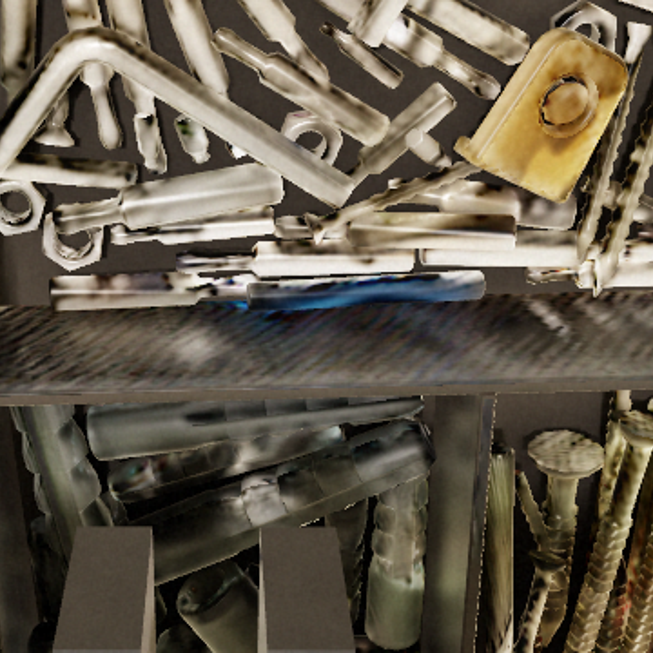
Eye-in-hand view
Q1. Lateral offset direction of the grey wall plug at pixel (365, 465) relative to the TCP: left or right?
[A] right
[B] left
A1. [A] right

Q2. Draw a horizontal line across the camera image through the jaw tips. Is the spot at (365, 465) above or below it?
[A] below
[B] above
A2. [B] above

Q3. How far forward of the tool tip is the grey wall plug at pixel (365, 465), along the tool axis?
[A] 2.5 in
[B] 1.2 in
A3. [B] 1.2 in

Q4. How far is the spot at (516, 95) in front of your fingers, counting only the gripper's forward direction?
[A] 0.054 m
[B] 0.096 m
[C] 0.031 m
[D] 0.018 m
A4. [C] 0.031 m

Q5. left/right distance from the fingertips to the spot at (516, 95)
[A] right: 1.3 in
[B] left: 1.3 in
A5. [A] right: 1.3 in

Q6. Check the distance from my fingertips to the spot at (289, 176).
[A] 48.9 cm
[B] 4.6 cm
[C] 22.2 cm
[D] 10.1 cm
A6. [B] 4.6 cm

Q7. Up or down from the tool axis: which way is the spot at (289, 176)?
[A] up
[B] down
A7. [A] up

